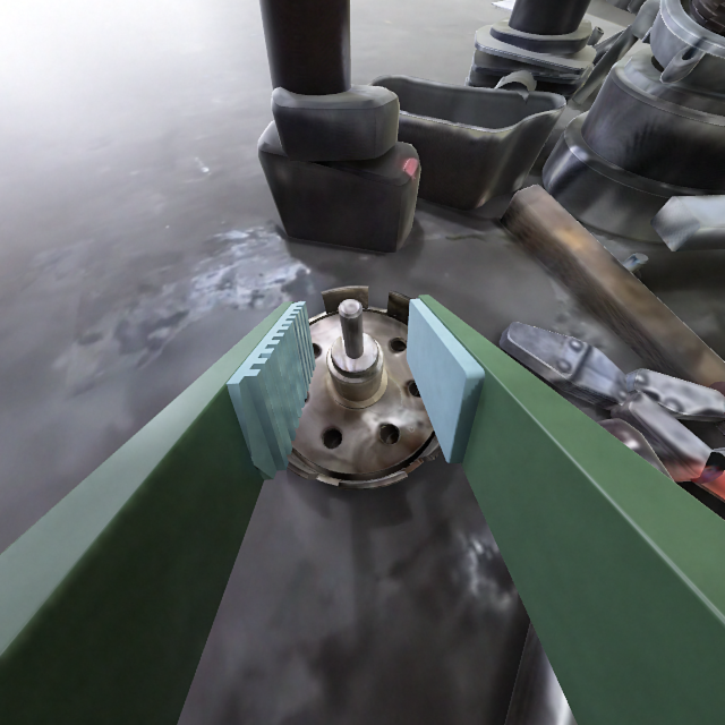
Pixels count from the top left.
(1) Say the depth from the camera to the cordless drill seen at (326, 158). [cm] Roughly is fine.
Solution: 17
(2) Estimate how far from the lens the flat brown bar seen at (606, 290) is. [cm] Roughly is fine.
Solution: 18
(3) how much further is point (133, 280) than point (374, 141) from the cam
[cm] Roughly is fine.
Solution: 6
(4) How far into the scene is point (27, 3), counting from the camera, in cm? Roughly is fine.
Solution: 73
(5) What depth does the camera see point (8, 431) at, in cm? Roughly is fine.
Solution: 16
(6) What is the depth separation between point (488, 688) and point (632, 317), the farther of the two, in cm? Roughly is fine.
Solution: 7
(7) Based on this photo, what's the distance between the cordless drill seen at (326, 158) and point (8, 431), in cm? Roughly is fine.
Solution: 29
